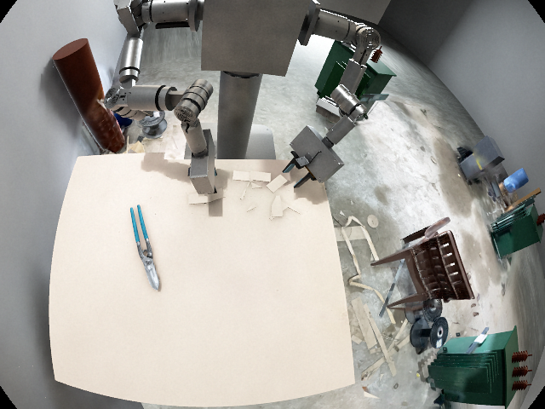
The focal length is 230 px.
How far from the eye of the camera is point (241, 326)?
1.851 feet

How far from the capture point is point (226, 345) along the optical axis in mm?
533

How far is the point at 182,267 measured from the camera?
60.4cm

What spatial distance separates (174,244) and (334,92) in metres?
0.63

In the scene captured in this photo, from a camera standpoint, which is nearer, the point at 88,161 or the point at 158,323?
the point at 158,323

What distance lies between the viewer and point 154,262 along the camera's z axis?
591 mm

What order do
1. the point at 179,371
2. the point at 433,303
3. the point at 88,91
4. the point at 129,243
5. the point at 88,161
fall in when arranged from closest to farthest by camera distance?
1. the point at 179,371
2. the point at 129,243
3. the point at 88,161
4. the point at 88,91
5. the point at 433,303

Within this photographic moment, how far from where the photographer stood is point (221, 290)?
0.60m

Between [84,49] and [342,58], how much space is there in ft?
6.87

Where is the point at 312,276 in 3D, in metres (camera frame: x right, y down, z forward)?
(0.121, 0.219, 0.656)

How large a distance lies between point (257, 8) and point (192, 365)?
3.249ft

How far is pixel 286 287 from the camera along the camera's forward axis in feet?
2.07

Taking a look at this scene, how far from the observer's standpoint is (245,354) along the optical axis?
530 mm

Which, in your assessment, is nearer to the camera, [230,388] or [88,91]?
[230,388]

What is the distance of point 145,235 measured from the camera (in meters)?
0.60

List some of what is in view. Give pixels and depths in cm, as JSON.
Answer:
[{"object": "brown plastic chair", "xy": [428, 253], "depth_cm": 110.8}, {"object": "blue handled metal shears", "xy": [146, 261], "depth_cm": 55.5}, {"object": "scrap strip", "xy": [377, 365], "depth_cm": 125.8}, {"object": "black cable spool", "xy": [417, 339], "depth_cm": 138.3}]

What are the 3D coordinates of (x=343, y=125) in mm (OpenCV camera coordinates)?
(190, -211, 558)

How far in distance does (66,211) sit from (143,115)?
460 millimetres
